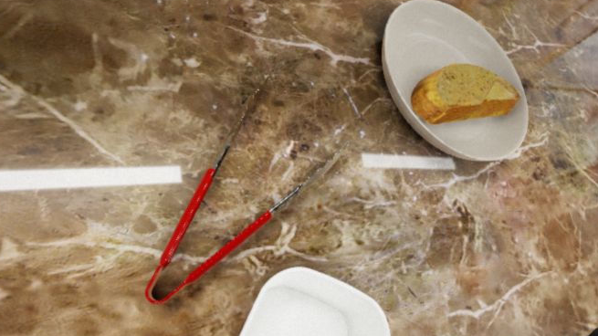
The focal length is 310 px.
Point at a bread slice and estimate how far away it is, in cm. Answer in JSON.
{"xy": [464, 85], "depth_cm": 42.0}
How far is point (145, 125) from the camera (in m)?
0.286
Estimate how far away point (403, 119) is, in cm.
41.4
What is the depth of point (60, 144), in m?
0.256
